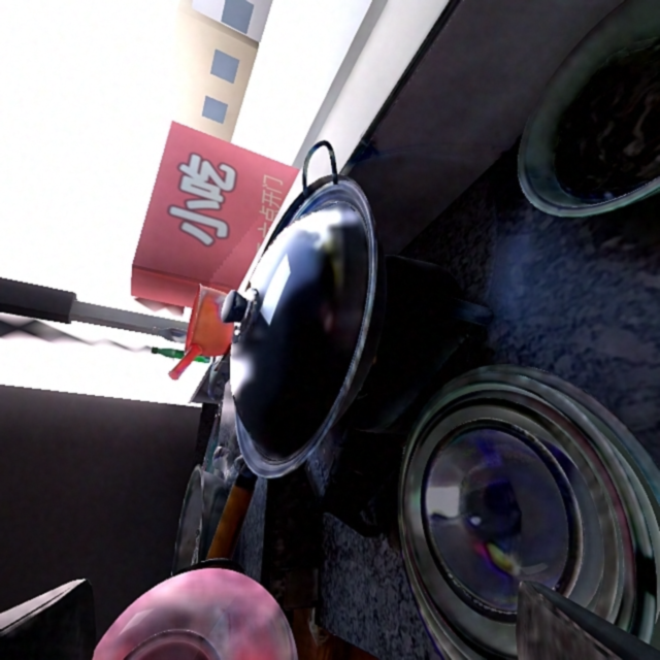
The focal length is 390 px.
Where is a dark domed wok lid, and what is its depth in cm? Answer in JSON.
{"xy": [275, 344], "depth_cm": 38.9}
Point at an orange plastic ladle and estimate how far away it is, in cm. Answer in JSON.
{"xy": [206, 326], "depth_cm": 97.7}
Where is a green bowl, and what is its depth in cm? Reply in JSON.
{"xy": [539, 153], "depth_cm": 39.5}
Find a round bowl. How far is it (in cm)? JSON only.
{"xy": [488, 474], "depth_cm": 36.5}
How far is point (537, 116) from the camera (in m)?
0.390
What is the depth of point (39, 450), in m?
1.476
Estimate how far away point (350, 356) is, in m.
0.350
